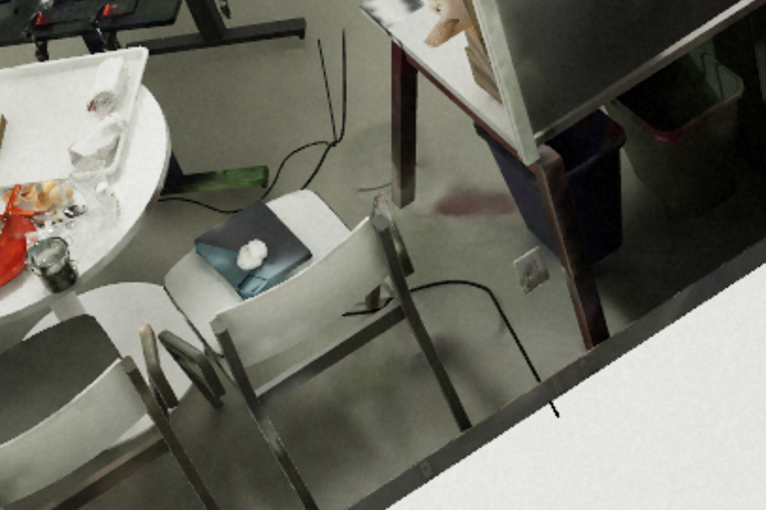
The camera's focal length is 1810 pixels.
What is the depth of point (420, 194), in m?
5.04
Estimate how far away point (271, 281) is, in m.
4.35
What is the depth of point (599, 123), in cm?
448.1
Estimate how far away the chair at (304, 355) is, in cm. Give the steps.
Physical span ~ 45.8 cm
Edge pixels: (241, 396), (408, 290)
Span in pixels = sqrt((408 - 241)**2 + (396 - 290)**2) = 198 px
Distance = focal length * physical span / span in pixels = 1810 * 45.8 / 198 = 418.7 cm
